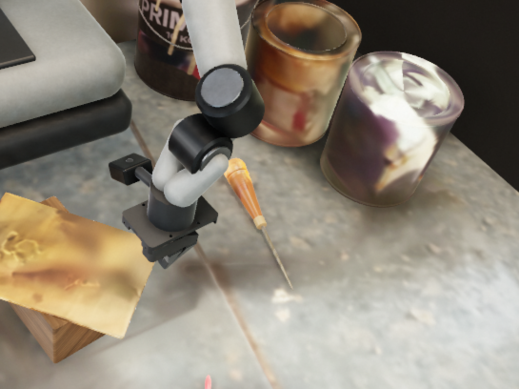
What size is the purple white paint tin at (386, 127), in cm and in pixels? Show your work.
Actual span ≈ 24.9 cm
Opposite edges: (350, 200), (421, 58)
Apparent span = √((421 − 350)² + (200 − 58)²) = 159 px
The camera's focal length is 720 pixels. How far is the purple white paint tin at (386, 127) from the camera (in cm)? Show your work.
Distance = focal length × actual span ÷ apparent span = 720 × 24.9 ÷ 159 = 112.8 cm
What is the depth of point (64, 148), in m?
1.081
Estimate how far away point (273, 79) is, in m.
1.142
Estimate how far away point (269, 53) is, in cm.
111.9
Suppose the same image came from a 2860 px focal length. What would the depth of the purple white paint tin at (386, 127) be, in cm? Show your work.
Distance = focal length × actual span ÷ apparent span = 2860 × 24.9 ÷ 159 = 447.9 cm
